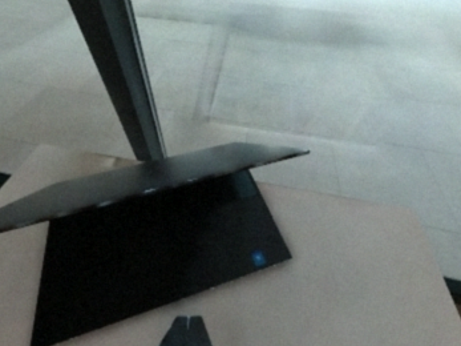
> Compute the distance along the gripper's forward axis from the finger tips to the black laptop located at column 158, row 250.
about 10 inches
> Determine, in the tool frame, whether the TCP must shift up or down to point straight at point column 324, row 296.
down
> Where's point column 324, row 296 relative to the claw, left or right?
right
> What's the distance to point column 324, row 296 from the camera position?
about 12 inches
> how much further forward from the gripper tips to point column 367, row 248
about 11 inches
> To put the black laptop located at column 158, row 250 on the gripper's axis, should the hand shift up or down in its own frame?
down
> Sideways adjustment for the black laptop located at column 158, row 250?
3 inches to the left
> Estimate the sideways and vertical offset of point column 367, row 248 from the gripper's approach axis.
11 inches to the right; 6 inches down
